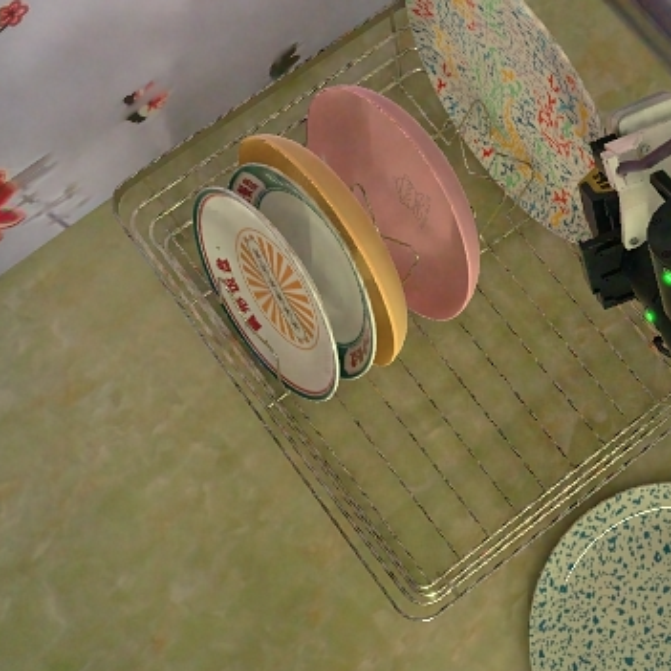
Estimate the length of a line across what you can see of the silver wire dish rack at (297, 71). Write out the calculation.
Real span: about 28.7 cm
Opposite edges: (256, 414), (531, 217)
Apparent span = sqrt((531 - 256)^2 + (414 - 217)^2) = 338 px
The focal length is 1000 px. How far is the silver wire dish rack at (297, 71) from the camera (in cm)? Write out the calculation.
Distance from the camera = focal length * real span / apparent span = 1000 * 28.7 / 338 = 84.9 cm
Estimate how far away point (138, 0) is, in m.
0.69
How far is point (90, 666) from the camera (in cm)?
78.6
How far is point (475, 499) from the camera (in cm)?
83.3
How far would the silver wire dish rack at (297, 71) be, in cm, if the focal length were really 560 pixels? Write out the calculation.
Distance from the camera = focal length * real span / apparent span = 560 * 28.7 / 338 = 47.6 cm
